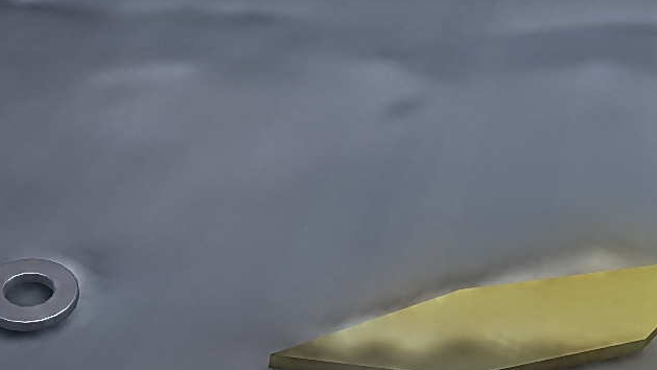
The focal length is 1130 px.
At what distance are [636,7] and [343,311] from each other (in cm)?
15.9

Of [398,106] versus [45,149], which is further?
[398,106]

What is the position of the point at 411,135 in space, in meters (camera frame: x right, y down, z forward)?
(0.018, -0.011, 0.244)

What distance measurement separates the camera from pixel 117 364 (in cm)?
18.0

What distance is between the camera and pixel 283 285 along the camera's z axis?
0.655ft

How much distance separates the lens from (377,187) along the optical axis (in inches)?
8.94

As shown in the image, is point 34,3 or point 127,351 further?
point 34,3

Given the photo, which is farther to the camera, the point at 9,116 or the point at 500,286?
the point at 9,116

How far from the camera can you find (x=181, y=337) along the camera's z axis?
18.6cm

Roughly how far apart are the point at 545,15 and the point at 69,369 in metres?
0.174

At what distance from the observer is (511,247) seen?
216mm

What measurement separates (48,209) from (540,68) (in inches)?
5.02

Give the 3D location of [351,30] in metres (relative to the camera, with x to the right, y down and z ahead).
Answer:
(0.006, -0.038, 0.280)

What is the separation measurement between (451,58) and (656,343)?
100 mm

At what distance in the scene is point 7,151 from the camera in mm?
222

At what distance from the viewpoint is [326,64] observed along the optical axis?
265 mm

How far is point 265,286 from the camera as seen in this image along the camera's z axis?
7.83 inches
